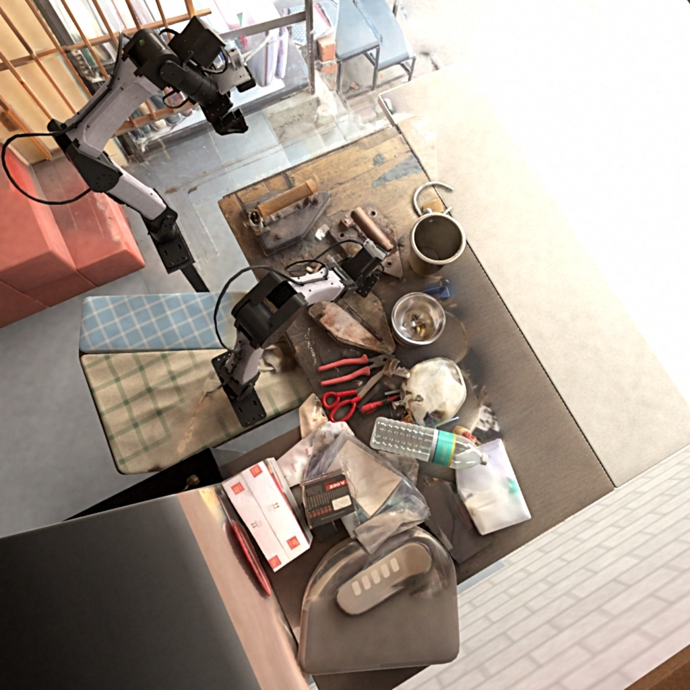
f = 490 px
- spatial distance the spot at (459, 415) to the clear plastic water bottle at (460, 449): 0.15 meters
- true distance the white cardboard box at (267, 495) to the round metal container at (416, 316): 0.59 meters
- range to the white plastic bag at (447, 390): 1.21 meters
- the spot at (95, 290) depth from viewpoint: 2.13 meters
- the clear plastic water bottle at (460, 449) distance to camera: 1.16 meters
